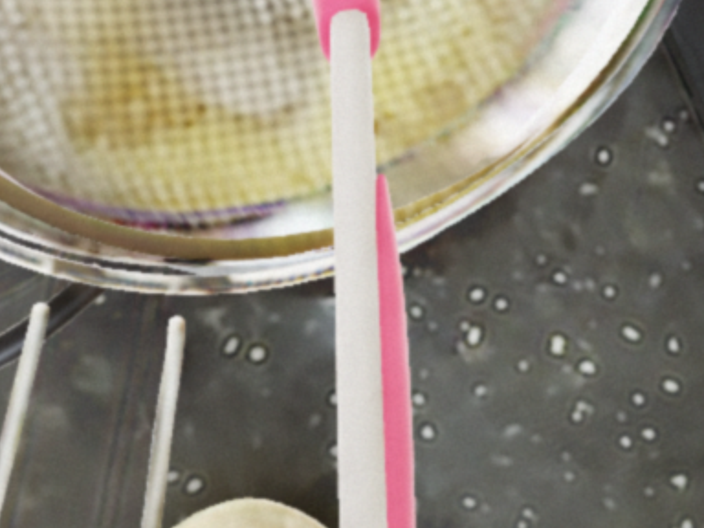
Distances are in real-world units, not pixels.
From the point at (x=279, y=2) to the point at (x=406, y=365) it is 21cm.
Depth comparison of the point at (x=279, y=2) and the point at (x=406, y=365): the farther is the point at (x=279, y=2).
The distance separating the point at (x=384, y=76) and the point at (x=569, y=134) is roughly 8cm.
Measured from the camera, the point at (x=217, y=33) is 28cm away.
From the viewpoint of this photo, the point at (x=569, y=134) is 20cm away.
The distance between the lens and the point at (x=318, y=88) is 27cm.
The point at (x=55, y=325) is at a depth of 22cm.
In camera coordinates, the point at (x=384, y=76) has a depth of 27cm.
